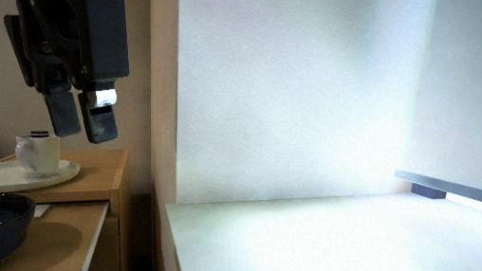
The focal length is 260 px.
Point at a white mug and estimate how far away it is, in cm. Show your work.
Pixel: (29, 149)
Edges: (16, 155), (59, 155)
Size in the image = 59 − 16 = 43 px
Actual size ≈ 10.0 cm
Depth = focal length × actual size ÷ size in the image = 260 × 10.0 ÷ 43 = 60.5 cm
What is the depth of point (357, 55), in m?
0.423
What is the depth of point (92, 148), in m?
1.266
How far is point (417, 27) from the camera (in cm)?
43.9
